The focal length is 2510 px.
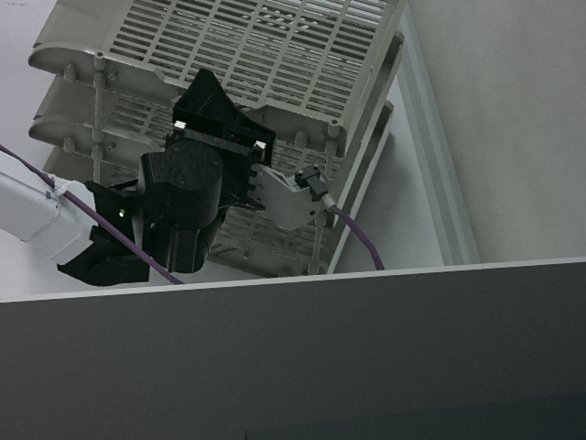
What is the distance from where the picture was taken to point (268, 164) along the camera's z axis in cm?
234.8

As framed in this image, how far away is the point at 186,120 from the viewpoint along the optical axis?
2.351 metres

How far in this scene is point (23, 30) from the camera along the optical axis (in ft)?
9.071

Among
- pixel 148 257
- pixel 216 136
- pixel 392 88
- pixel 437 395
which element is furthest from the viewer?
pixel 392 88

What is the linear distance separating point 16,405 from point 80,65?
1.805 ft

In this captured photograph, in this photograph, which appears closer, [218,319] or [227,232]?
[218,319]

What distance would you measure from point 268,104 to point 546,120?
0.262 m

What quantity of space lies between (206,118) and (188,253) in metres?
0.139

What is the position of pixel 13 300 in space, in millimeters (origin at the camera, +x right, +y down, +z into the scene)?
(-206, 59, 1857)

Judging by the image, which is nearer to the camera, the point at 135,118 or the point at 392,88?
the point at 135,118

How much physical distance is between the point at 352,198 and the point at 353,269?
3.60 inches

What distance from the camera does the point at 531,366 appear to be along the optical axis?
79.65 inches

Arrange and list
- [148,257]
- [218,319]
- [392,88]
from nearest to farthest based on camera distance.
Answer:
[218,319] → [148,257] → [392,88]

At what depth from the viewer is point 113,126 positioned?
100.04 inches

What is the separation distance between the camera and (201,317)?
190.6 centimetres

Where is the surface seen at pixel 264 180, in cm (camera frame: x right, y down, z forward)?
(-2.7, -3.7, 233.8)

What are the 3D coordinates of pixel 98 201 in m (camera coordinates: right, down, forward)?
(-0.175, -0.017, 2.264)

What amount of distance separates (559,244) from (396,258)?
1.034 feet

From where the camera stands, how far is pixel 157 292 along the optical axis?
1.874m

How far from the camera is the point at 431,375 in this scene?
2.012 metres

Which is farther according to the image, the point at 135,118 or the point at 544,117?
the point at 135,118

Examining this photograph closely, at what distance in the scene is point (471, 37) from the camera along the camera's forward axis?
2.582m

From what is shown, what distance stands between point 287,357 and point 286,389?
0.043 metres
